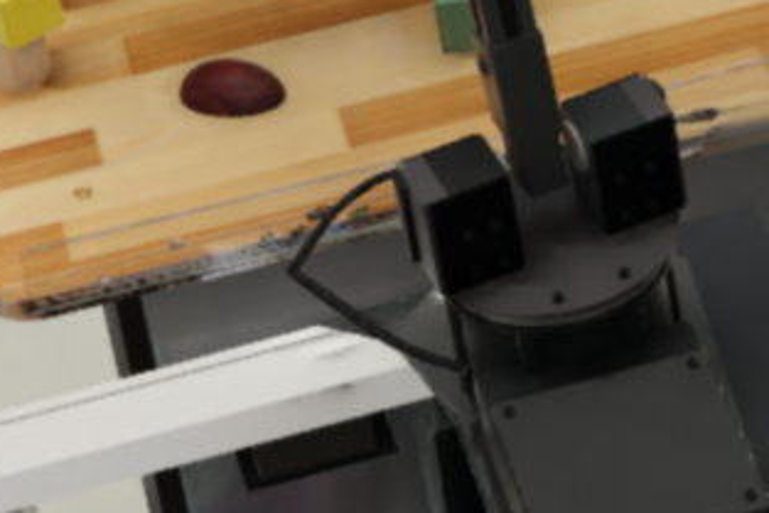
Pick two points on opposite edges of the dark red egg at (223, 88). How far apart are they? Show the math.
True size ≈ 4.8 cm
Edges: (179, 88), (284, 88)
Size in the image = 284 − 179 = 105 px
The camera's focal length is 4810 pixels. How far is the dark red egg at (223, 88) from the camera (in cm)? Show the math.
Distance from the camera = focal length × true size ÷ size in the image = 4810 × 4.8 ÷ 105 = 219.9 cm
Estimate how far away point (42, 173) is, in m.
2.165
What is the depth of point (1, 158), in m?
2.179
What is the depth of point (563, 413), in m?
1.865
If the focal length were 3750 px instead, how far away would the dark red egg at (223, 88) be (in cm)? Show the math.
Distance from the camera = focal length × true size ÷ size in the image = 3750 × 4.8 ÷ 105 = 171.4 cm
